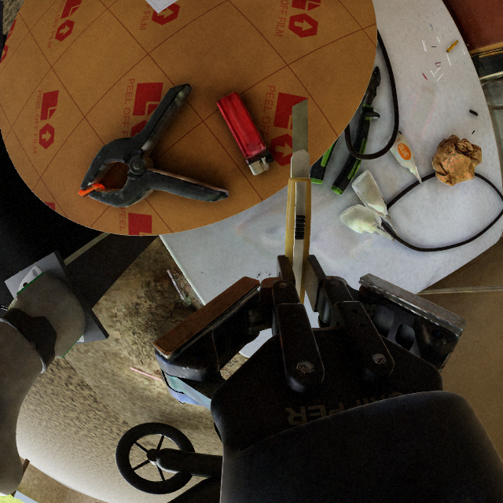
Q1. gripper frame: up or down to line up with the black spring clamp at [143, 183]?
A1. up

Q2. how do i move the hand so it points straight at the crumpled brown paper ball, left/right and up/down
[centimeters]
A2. right by 23.3, up by 8.6

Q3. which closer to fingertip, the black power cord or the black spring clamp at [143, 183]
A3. black spring clamp

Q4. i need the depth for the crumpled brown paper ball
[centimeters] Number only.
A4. 24.8

